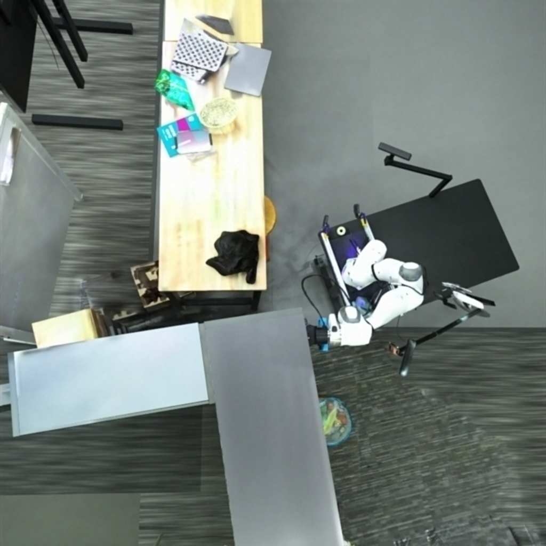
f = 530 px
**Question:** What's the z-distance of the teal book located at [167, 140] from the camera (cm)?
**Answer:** 301

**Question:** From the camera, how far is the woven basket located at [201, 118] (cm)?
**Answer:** 303

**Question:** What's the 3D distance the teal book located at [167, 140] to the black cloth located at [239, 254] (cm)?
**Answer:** 79

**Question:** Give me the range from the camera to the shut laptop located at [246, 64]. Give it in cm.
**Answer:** 315

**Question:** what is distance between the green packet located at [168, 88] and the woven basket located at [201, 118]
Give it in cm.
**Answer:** 28

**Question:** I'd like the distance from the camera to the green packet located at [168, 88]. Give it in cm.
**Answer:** 307

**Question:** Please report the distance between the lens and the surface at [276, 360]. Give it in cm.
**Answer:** 196

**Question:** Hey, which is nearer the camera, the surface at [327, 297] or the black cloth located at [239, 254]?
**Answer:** black cloth located at [239, 254]

